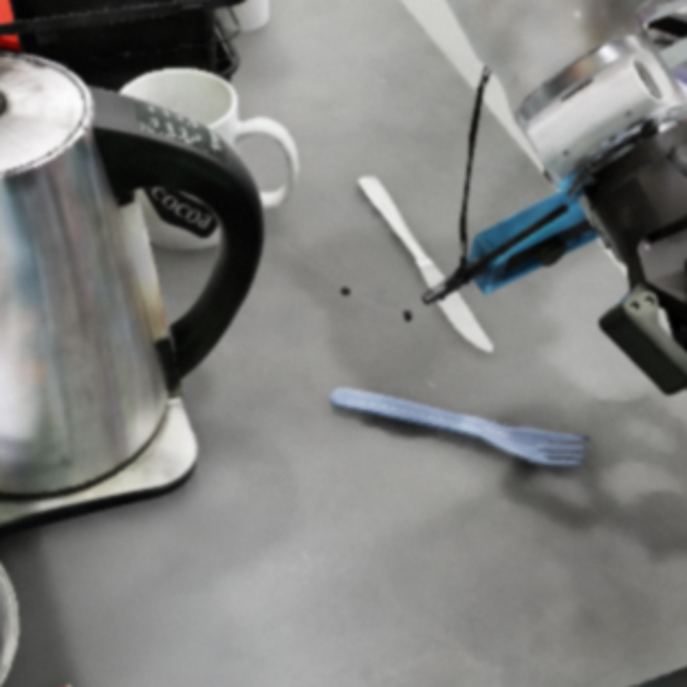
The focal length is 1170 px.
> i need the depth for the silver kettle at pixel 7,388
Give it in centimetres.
64.8 centimetres
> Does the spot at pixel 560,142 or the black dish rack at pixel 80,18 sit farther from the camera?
the black dish rack at pixel 80,18
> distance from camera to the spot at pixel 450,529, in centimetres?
71.3 centimetres
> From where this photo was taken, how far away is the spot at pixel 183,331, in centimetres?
74.2 centimetres
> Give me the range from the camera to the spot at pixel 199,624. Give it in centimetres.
66.5 centimetres
